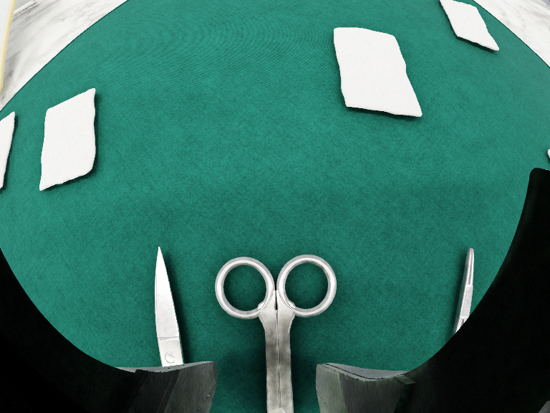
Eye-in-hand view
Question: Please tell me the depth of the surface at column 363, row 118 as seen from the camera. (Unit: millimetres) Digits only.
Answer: 155

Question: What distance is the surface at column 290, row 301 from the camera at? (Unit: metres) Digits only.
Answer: 0.122

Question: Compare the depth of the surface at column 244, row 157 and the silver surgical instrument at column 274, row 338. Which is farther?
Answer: surface at column 244, row 157

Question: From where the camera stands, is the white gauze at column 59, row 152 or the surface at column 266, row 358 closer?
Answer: surface at column 266, row 358

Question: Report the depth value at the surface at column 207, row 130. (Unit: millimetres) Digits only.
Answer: 154

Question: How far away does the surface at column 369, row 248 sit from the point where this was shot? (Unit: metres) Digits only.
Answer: 0.134

